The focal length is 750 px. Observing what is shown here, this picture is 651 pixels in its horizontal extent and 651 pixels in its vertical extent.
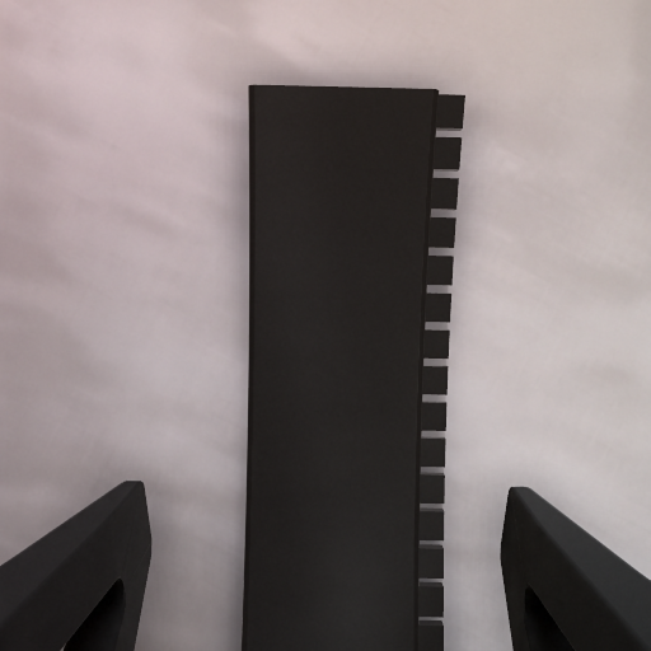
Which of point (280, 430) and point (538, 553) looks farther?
point (280, 430)

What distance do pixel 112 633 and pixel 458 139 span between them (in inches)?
3.47

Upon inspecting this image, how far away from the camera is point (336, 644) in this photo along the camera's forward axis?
123mm

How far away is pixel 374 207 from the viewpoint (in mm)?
120

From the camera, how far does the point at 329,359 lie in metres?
0.12

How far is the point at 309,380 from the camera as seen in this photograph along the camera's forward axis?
125 millimetres

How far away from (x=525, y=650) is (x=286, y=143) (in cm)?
8.2

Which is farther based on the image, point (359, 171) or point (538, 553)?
point (359, 171)

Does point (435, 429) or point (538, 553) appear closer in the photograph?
point (538, 553)

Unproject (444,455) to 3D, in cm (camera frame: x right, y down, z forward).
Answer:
(2.0, 2.2, 12.6)

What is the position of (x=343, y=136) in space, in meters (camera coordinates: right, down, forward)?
(0.003, -0.029, 0.117)

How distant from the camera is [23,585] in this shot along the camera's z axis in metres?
0.08

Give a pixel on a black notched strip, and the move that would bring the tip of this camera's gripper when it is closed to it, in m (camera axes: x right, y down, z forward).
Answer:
(321,412), offset (-0.001, -0.015, 0.009)

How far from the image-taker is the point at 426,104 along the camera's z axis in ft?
0.38

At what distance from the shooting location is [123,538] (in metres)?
0.10

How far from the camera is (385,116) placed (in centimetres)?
11.6
